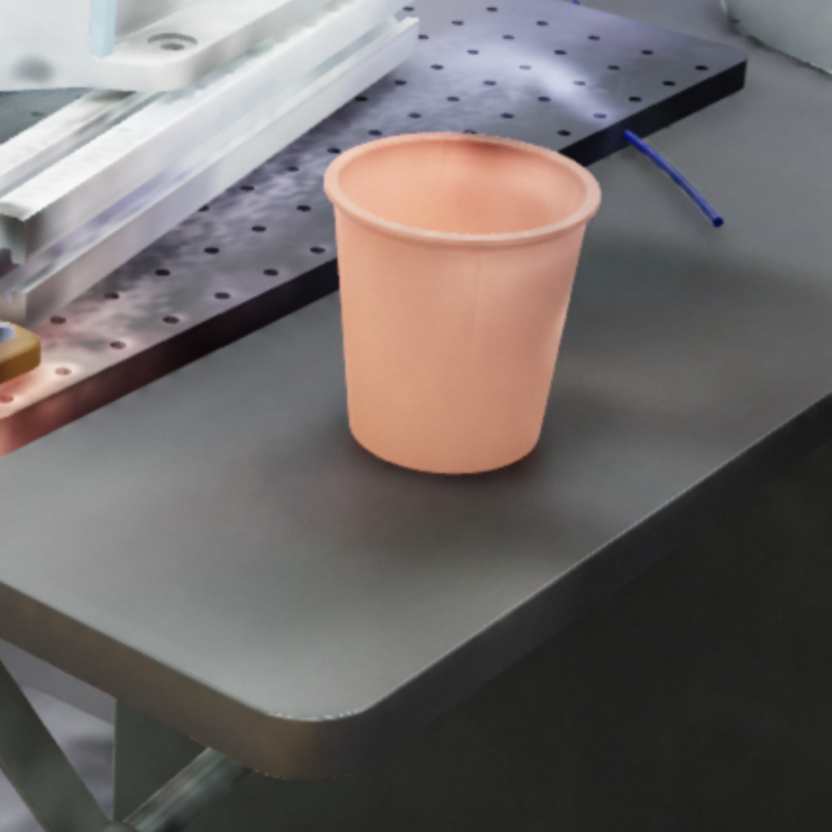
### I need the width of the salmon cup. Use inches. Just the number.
2.5

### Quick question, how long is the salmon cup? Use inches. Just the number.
4.1

